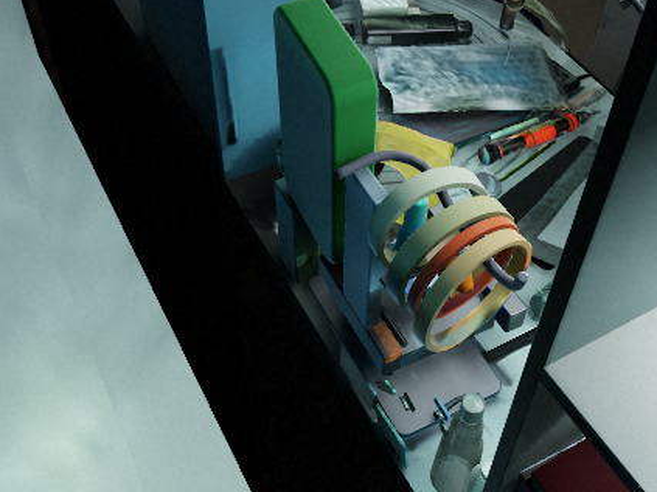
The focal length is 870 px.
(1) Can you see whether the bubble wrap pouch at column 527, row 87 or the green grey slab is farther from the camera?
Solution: The bubble wrap pouch
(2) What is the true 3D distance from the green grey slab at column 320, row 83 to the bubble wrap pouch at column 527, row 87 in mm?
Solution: 367 mm
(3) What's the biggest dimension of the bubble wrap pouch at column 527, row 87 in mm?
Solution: 164 mm
